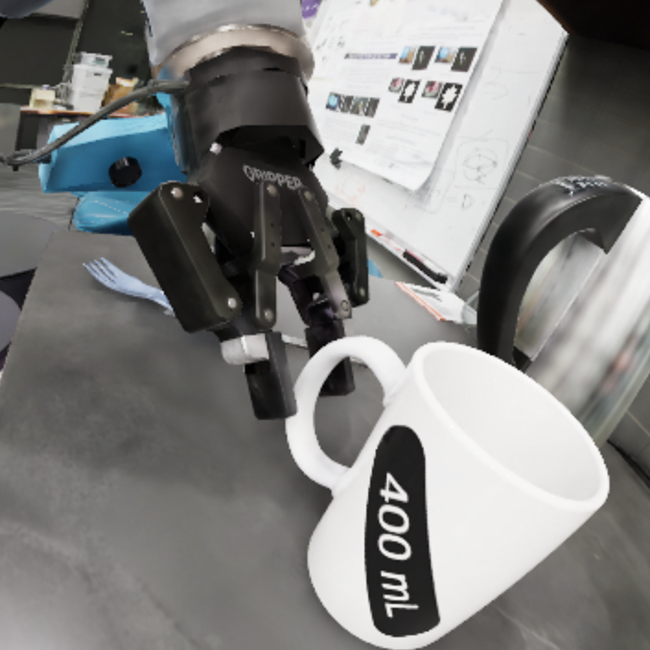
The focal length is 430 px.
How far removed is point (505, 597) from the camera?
0.619 ft

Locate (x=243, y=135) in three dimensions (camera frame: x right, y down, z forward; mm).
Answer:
(-33, -84, 175)

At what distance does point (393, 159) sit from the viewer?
3.591 feet

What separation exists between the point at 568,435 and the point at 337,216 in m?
0.160

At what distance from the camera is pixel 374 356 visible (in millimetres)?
166

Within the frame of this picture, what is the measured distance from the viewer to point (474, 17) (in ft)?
2.786

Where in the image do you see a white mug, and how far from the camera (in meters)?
(422, 558), 0.120 meters

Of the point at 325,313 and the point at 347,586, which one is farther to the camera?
the point at 325,313

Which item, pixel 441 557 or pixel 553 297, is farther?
pixel 553 297

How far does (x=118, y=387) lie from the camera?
227 mm

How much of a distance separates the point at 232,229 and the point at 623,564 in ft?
1.202

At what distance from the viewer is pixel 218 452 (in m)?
0.213

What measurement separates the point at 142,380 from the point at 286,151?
15.4cm

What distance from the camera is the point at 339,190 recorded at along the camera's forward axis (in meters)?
1.351

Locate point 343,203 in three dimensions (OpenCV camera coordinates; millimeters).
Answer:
(62, -384, 1322)

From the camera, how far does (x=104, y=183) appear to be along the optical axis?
22.9cm

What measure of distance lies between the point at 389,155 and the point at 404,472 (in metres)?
1.122

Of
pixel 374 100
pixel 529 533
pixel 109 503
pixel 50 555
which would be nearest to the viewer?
pixel 529 533
